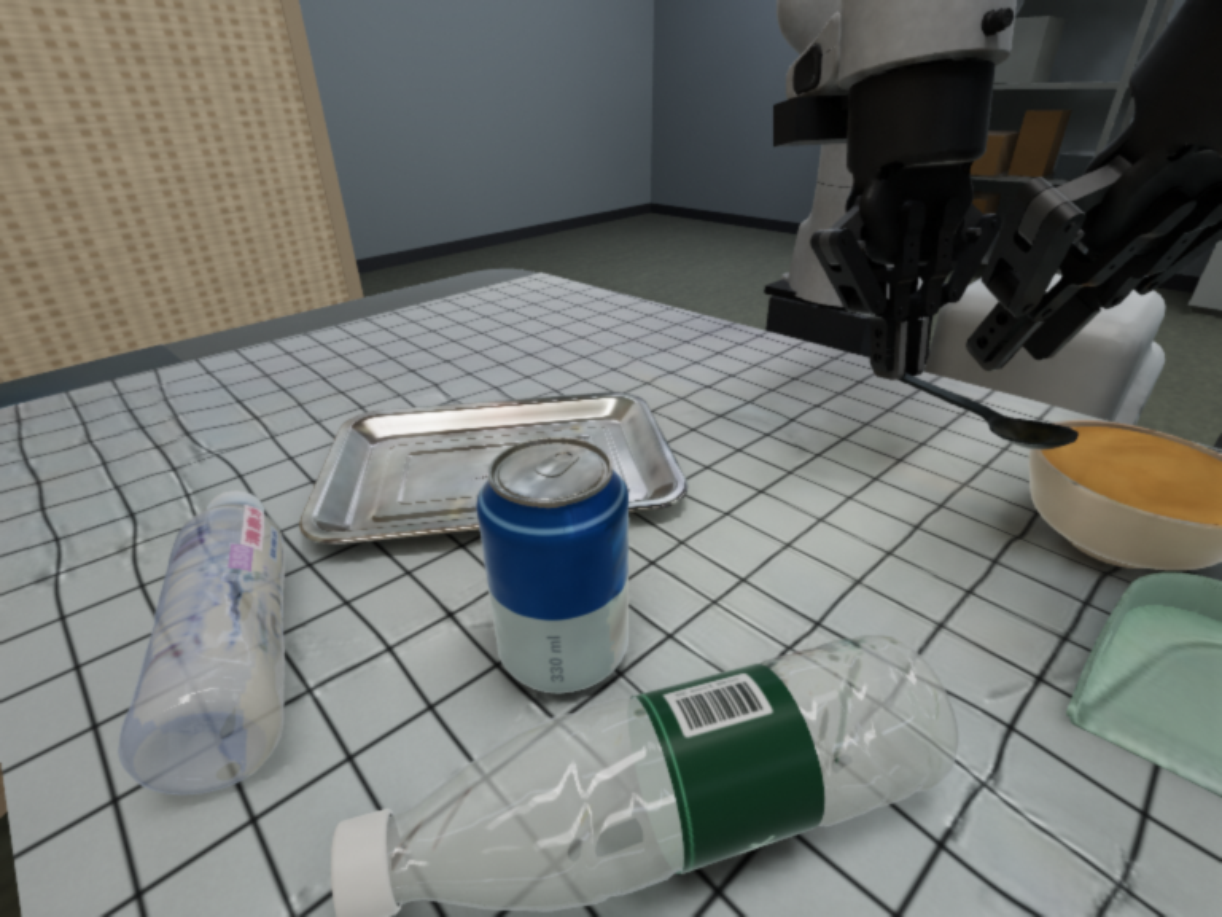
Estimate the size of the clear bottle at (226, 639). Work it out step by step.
Physical size ~ 14.5 cm
Edges: (183, 794), (263, 512)
Size in the image = sqrt((263 - 183)**2 + (794 - 512)**2) = 293 px
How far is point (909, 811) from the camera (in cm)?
25.3
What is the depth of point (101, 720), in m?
0.295
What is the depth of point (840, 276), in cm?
37.7
